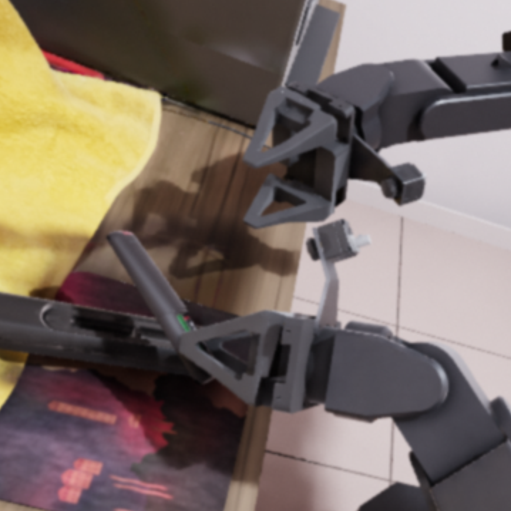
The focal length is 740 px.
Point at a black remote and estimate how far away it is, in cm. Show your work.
Location: (111, 339)
Opposite edges: (76, 359), (84, 306)
Apparent span = sqrt((84 - 76)**2 + (359 - 306)**2) = 54 px
Real span ~ 4.4 cm
Distance = focal length * real span / apparent span = 740 * 4.4 / 54 = 60.3 cm
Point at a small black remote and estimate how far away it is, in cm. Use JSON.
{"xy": [140, 266], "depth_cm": 55.3}
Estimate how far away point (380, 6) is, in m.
1.71
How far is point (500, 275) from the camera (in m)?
2.12
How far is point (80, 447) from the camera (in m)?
0.57
